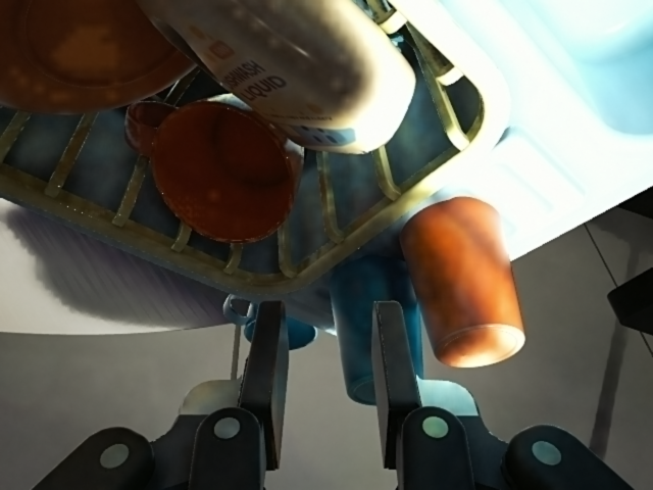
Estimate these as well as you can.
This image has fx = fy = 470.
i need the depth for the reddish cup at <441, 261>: Somewhere near 0.168 meters.
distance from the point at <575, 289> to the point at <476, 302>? About 1.457 meters, straight-line.
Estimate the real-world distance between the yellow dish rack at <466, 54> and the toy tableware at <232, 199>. Best guess: 0.122 meters.
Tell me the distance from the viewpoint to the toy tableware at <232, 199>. I'd say 0.216 meters.
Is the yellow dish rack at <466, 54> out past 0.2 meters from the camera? no
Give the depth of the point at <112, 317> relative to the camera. Close to 0.428 meters.
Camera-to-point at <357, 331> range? Around 0.189 meters.
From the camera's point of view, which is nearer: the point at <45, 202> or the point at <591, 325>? The point at <45, 202> is in front.
